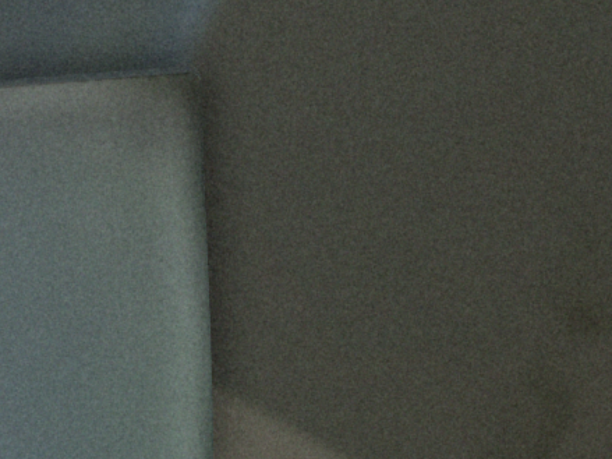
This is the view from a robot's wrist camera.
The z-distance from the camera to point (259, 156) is 18.9 cm.
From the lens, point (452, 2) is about 18.8 cm away.
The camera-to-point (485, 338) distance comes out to 19.3 cm.
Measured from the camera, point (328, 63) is 18.8 cm away.
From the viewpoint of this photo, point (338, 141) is 18.9 cm away.
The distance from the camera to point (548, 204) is 19.1 cm.
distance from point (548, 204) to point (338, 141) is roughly 2.3 cm
